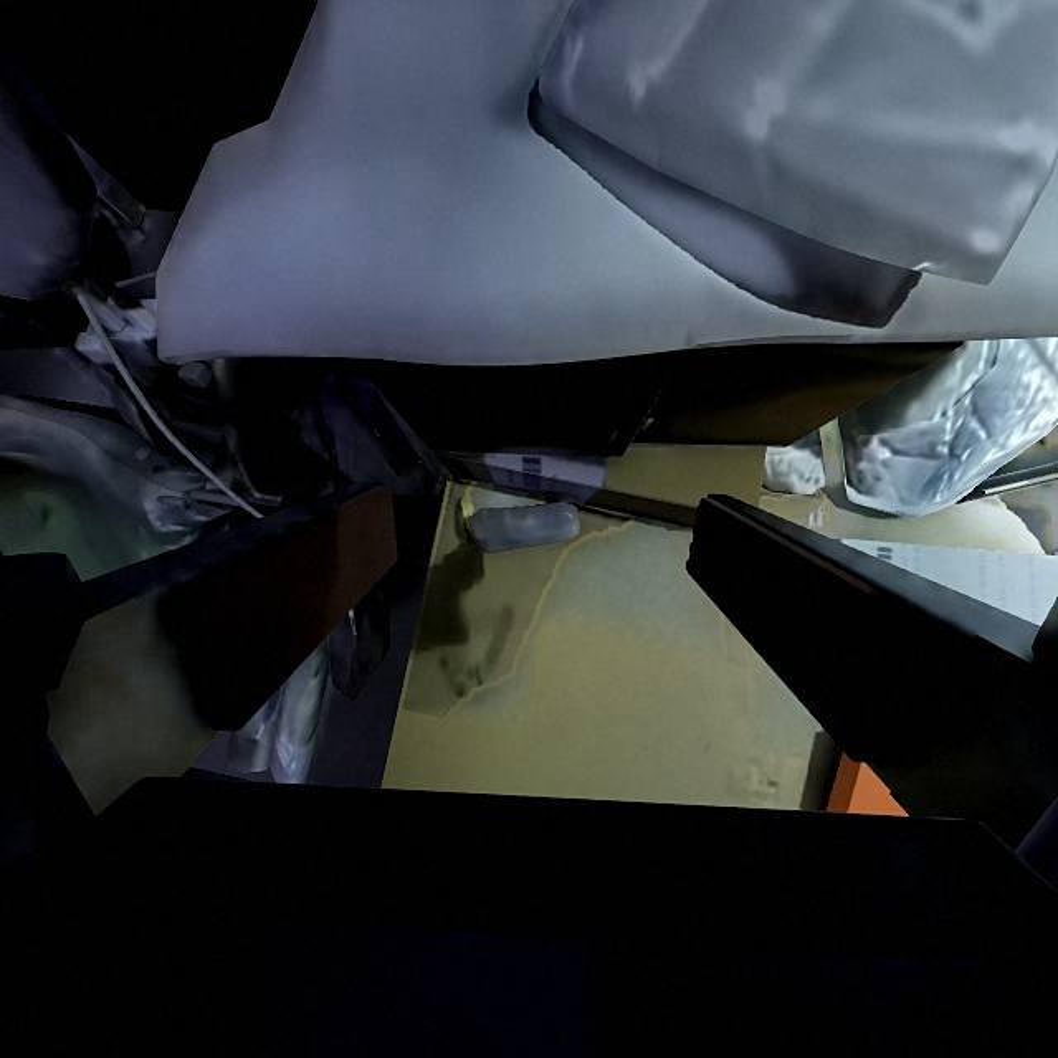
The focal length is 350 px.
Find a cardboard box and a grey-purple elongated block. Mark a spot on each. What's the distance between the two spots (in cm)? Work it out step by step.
Cardboard box: pixel (700, 470), depth ≈ 17.7 cm
Grey-purple elongated block: pixel (523, 526), depth ≈ 19.8 cm
Offset in the image plane ≈ 9.4 cm
Depth offset = 19.8 - 17.7 = 2.1 cm
Total distance = √(offset in the image plane² + depth offset²) = √(9.4² + 2.1²) = 9.6 cm
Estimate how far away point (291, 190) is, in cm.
9.9
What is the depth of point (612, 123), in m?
0.088
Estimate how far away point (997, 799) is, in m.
0.031
